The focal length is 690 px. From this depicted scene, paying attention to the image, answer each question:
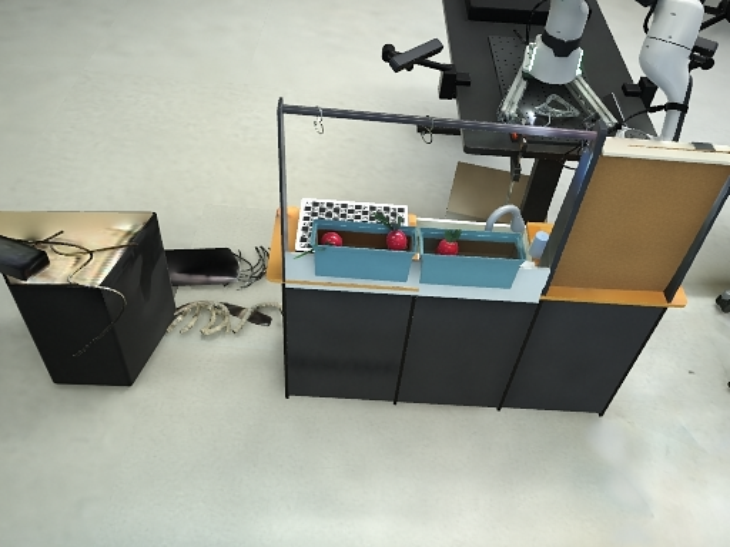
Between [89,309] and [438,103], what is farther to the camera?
[438,103]

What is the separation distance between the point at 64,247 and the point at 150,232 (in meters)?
0.239

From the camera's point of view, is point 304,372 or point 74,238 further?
point 304,372

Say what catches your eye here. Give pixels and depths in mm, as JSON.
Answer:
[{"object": "red radish", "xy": [398, 241], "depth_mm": 1677}, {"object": "black box", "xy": [106, 302], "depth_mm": 1895}, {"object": "blue planter box", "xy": [484, 259], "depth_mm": 1661}, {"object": "rope", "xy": [227, 325], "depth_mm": 2370}, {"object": "black case", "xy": [177, 259], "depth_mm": 2532}, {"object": "grey faucet", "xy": [516, 221], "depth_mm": 1760}]

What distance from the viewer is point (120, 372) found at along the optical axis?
83.74 inches

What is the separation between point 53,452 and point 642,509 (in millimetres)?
1748

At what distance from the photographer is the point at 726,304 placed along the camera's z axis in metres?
2.558

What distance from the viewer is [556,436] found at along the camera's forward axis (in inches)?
85.83

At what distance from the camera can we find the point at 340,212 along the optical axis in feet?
6.268

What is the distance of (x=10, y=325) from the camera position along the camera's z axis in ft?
7.627

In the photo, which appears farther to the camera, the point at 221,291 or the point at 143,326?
the point at 221,291

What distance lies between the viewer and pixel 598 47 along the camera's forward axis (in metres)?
2.437

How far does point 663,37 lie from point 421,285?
2.703 feet

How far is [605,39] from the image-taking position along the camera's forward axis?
2.484 meters

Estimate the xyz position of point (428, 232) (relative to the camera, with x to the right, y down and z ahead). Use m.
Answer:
(0.159, -0.102, 1.721)

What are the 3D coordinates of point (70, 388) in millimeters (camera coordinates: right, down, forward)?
(-932, 363, 2175)

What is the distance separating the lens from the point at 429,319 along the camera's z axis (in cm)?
189.7

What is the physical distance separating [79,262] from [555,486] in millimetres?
1525
